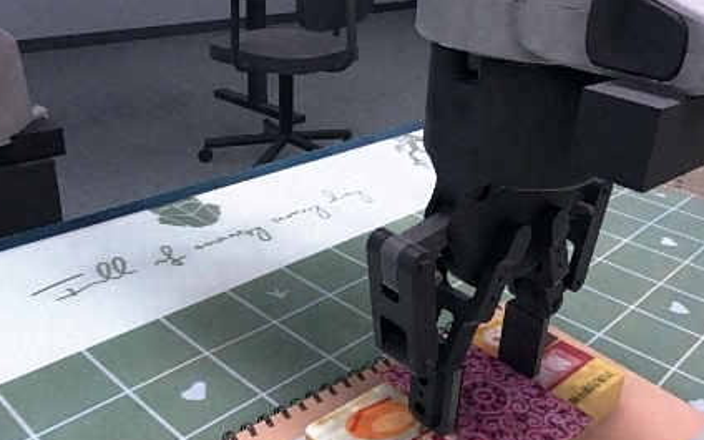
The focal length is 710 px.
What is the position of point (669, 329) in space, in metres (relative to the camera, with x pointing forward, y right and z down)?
(0.452, 0.208, 0.072)

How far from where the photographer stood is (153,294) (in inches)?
18.55

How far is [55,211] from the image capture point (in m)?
0.70

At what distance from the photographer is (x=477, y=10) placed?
22.8cm

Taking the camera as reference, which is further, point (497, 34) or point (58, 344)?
point (58, 344)

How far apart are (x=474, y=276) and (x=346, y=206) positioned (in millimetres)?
333

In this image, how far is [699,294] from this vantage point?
0.49 metres

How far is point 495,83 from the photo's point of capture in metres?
0.24

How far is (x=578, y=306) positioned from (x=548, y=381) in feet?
0.45

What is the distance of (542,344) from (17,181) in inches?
20.64

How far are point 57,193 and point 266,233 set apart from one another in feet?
0.85

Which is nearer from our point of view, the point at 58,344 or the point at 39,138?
the point at 58,344

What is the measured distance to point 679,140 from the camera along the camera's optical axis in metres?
0.20

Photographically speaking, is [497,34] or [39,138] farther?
[39,138]

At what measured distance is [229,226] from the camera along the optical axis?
56.6cm

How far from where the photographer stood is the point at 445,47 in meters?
0.25

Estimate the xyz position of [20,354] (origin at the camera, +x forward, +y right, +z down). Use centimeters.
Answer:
(41.0, -18.4, 7.5)
